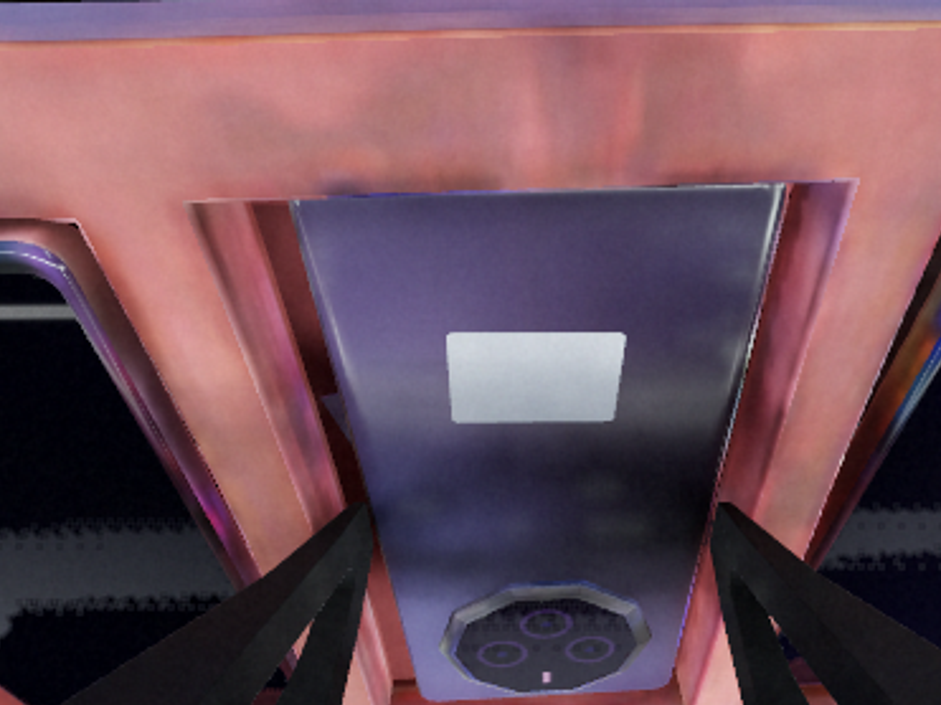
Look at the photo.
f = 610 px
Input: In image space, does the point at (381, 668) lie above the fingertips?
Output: No.
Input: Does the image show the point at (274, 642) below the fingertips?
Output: Yes.
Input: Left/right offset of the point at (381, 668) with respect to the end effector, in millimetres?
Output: Around 47 millimetres to the left.
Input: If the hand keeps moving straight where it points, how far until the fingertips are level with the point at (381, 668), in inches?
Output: Roughly 0.2 inches.
